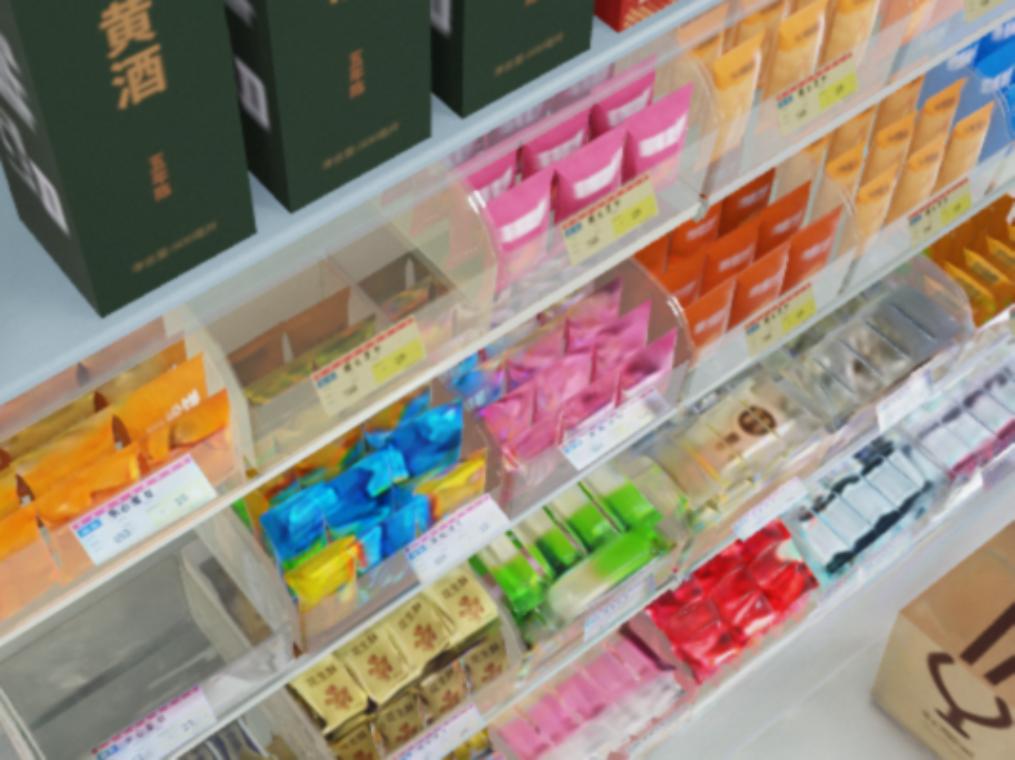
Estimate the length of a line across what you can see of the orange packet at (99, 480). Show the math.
Real span ≈ 8.1 cm
Opposite edges: (38, 517), (136, 458)
Span in the image = √((136 - 38)² + (517 - 458)²) = 114 px
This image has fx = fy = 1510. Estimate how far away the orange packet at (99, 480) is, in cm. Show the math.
Distance = focal length × real span / span in the image = 1510 × 8.1 / 114 = 107.3 cm
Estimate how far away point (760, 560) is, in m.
1.974
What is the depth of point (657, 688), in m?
1.919
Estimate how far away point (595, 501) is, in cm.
180.4
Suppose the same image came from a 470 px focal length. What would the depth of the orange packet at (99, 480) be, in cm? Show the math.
Distance = focal length × real span / span in the image = 470 × 8.1 / 114 = 33.4 cm
